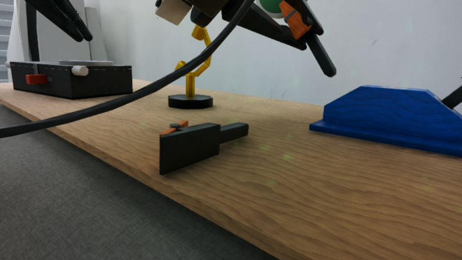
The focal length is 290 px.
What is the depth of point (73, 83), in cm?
32.4
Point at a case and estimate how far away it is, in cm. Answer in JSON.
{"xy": [100, 82], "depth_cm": 35.1}
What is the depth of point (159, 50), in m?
1.04
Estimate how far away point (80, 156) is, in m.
0.23
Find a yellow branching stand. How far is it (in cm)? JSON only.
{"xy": [181, 103], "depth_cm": 29.2}
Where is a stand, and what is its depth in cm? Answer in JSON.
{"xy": [393, 124], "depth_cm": 20.4}
